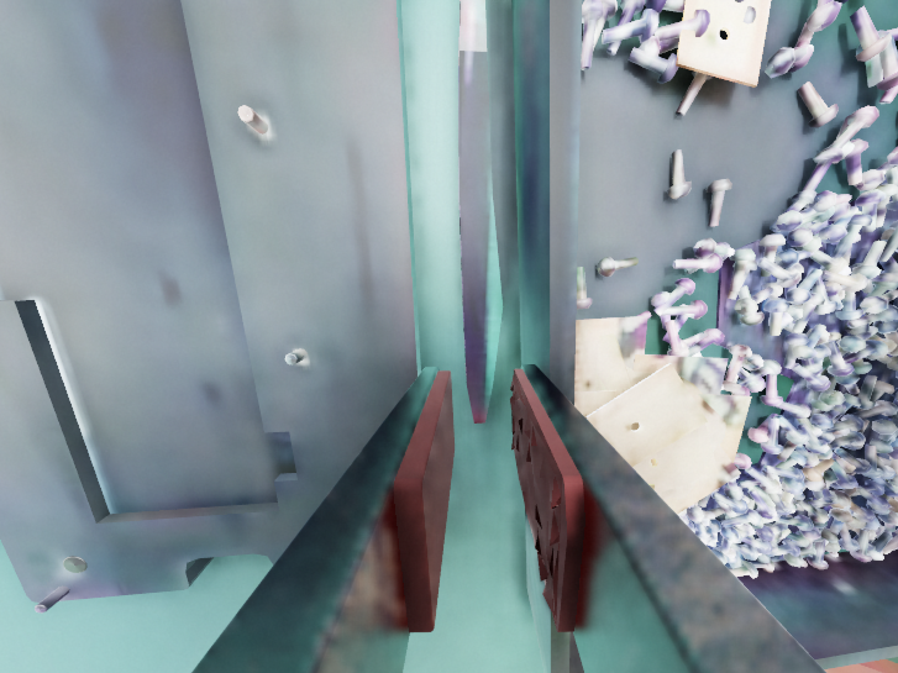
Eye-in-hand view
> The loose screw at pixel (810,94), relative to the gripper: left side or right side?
Right.
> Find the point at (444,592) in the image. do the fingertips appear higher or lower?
The fingertips are higher in the image.
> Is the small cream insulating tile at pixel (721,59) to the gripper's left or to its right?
I'd say right.
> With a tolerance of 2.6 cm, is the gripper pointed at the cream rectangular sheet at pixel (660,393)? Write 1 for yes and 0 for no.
0
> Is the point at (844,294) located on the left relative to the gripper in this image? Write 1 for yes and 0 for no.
0
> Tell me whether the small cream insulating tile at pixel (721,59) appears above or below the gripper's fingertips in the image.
The small cream insulating tile at pixel (721,59) appears above the gripper's fingertips in the image.
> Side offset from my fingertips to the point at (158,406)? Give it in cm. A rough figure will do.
Maybe 9 cm left.
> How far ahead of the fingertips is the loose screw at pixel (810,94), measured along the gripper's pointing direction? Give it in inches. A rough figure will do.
Approximately 1 in.
